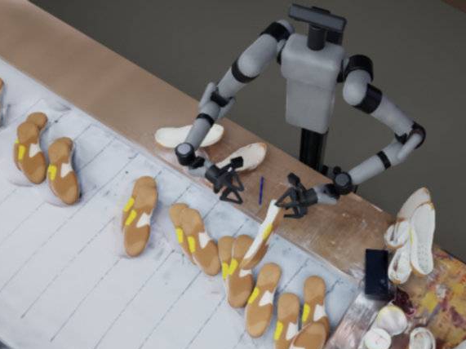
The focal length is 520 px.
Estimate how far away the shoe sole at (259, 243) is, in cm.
171.1
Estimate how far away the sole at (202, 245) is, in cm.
191.6
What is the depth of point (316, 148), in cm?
229.4
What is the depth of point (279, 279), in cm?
182.4
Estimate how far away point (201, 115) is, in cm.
184.3
